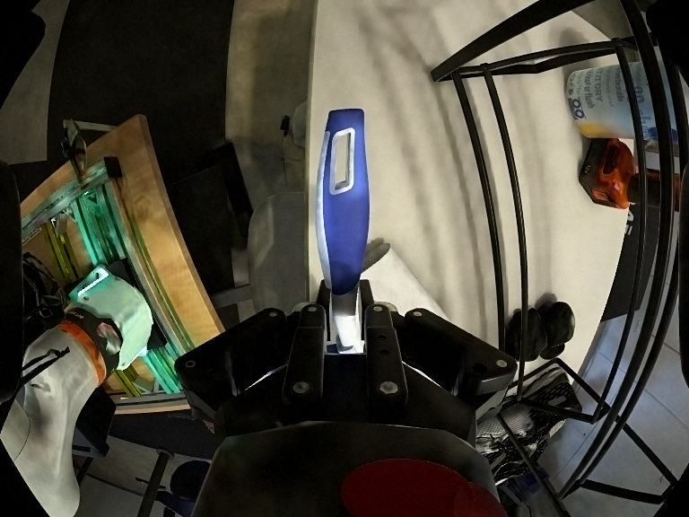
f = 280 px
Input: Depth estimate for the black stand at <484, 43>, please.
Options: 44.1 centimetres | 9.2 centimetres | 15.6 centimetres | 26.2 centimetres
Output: 15.6 centimetres
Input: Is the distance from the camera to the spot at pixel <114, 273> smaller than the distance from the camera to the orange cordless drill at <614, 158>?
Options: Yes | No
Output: No
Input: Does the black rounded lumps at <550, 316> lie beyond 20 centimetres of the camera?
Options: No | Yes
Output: Yes
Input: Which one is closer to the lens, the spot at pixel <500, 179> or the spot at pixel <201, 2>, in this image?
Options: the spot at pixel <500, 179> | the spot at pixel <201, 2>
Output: the spot at pixel <500, 179>
